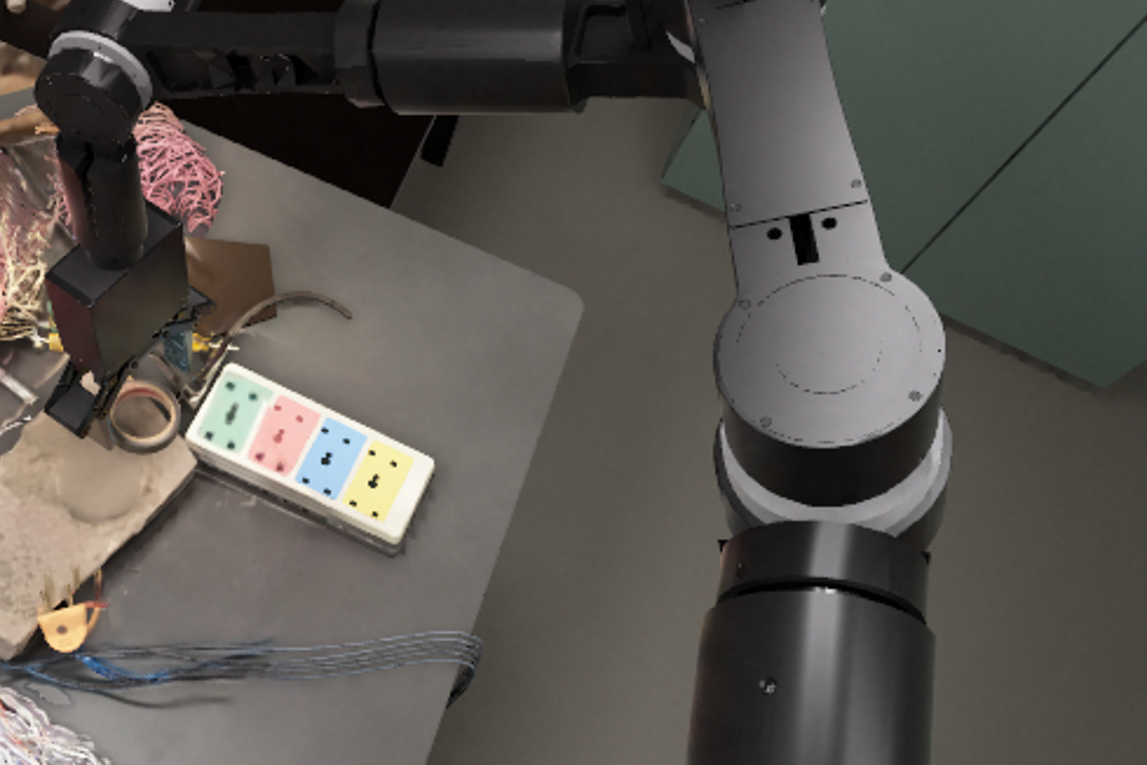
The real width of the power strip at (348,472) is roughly 3.7 in.
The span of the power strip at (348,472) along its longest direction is 8.0 in.
